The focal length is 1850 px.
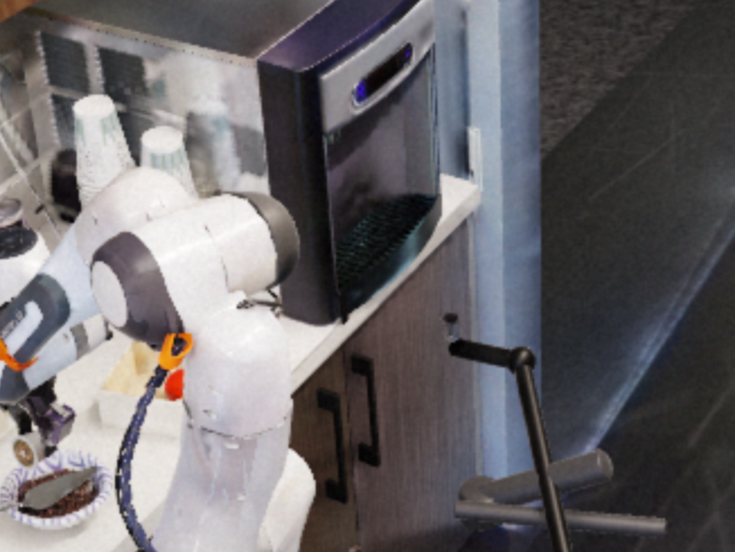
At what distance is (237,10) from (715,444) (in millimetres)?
1628

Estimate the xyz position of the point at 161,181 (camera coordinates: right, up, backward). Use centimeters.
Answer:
(-21.1, 9.7, -188.5)

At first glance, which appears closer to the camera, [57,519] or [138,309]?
[138,309]

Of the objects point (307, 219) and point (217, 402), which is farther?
point (307, 219)

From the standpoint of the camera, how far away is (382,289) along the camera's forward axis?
2852 mm

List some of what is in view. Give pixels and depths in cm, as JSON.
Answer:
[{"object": "patterned paper bowl", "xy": [23, 478], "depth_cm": 250.2}]

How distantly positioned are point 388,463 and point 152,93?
0.78m

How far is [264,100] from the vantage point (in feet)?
8.52

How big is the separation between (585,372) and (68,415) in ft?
6.33

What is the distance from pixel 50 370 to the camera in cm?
213.5

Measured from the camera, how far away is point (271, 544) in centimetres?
197.0

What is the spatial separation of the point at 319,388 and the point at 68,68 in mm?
617

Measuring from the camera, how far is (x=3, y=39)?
2.89 meters

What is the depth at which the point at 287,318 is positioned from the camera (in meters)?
2.81

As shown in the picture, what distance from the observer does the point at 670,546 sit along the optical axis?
11.795 feet

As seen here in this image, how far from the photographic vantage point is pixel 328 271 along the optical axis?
2.74m

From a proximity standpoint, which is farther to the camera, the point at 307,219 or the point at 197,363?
the point at 307,219

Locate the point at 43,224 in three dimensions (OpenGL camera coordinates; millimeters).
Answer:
(-540, 87, -3071)
